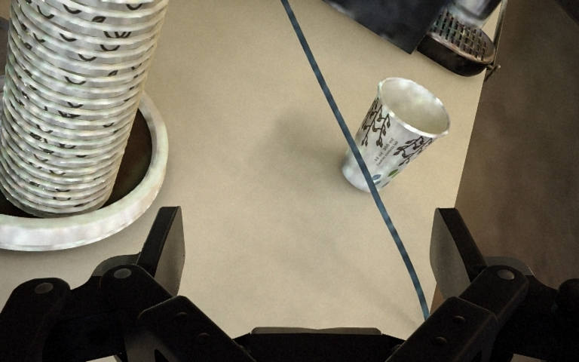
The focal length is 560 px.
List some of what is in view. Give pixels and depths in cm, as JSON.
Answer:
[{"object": "cable", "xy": [347, 133], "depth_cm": 52.3}, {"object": "paper cup", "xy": [391, 145], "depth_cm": 58.8}]

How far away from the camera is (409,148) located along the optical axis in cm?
58.8

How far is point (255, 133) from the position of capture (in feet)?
2.095

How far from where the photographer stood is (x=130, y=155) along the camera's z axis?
50.9 centimetres

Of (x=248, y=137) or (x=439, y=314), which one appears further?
(x=248, y=137)

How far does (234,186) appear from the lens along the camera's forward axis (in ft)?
1.875

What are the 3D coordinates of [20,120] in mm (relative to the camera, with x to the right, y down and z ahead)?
(-177, -40, 372)

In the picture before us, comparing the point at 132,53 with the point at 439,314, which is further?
the point at 132,53

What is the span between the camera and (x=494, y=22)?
1186mm

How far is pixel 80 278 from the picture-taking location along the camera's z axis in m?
0.440

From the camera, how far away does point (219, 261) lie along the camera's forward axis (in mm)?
505

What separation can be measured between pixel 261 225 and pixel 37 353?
16.93 inches

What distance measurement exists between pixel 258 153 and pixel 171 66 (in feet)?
0.489

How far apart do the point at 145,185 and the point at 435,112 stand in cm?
32.8

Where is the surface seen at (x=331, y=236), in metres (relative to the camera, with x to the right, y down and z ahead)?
(0.043, 0.057, 0.582)

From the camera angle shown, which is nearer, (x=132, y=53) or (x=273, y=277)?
(x=132, y=53)

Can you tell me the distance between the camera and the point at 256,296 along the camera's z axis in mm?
497

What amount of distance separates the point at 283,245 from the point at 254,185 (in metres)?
0.075
